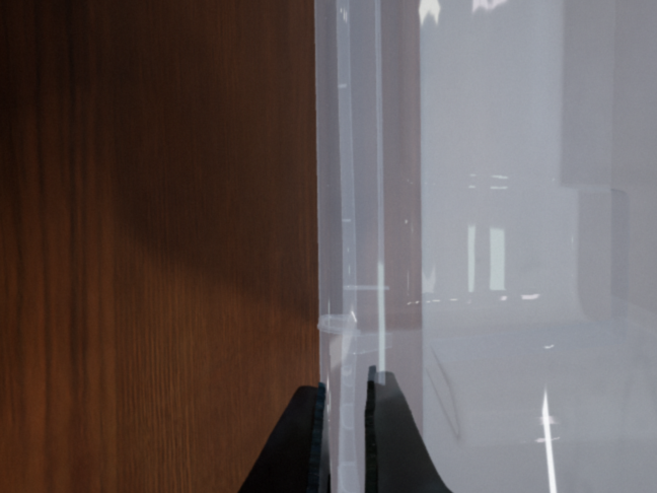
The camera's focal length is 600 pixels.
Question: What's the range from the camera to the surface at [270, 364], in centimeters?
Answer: ~29.4 cm

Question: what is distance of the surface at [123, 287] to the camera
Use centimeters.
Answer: ~20.1 cm

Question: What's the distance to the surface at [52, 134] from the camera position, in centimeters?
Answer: ~17.3 cm

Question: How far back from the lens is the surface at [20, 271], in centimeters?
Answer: ~16.5 cm

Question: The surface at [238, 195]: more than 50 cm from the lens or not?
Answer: Nope

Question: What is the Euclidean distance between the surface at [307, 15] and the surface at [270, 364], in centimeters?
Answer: ~18.5 cm

